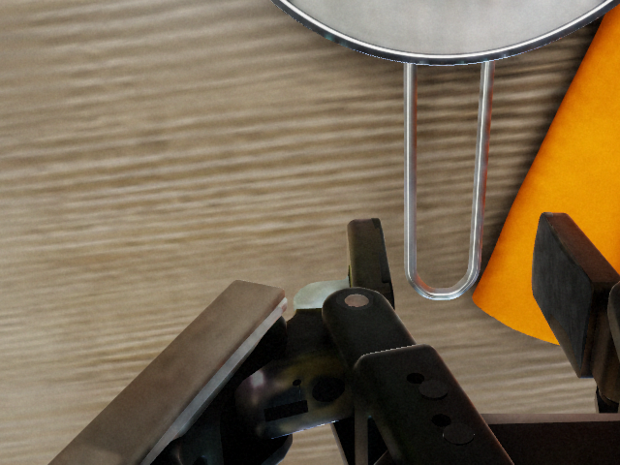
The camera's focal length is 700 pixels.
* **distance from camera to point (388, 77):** 20.4cm.
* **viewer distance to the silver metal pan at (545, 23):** 17.5cm.
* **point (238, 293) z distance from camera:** 12.0cm.
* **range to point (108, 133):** 21.4cm.
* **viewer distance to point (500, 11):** 18.1cm.
